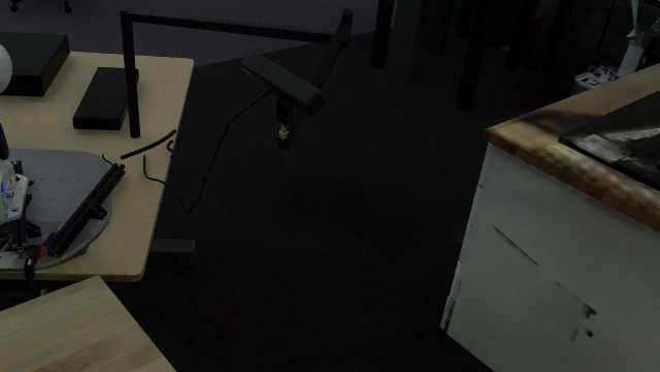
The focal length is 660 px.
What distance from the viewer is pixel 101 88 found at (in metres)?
1.85

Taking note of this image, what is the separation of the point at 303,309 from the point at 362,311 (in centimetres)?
21.7

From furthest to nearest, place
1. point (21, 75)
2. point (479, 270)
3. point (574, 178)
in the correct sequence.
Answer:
1. point (479, 270)
2. point (21, 75)
3. point (574, 178)

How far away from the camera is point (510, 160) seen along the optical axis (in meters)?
1.82

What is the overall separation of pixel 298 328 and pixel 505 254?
0.81 meters

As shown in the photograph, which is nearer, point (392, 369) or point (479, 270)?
point (479, 270)

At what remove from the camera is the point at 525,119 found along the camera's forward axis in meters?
1.90

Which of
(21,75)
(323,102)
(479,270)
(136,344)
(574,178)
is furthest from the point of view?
(479,270)

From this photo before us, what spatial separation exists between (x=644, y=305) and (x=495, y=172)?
512mm

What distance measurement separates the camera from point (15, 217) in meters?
1.34

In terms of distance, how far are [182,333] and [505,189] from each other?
3.889 feet

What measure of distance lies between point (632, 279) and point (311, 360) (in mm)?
1056

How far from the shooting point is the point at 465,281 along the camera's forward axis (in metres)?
2.08

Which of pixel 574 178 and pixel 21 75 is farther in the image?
pixel 21 75

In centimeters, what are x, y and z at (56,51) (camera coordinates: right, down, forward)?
(-81.5, -40.1, 197.0)

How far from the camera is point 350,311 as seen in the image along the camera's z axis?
243.3cm

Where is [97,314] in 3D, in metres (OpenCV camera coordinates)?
(-0.382, 0.211, 1.087)

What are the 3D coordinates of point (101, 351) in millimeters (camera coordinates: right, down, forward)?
(-352, 255, 1021)

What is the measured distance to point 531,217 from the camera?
181.5 centimetres

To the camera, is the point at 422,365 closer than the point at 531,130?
No

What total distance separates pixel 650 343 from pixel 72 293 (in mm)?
1350

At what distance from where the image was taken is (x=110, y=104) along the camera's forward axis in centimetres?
177.7

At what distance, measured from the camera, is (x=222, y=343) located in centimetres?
224.0
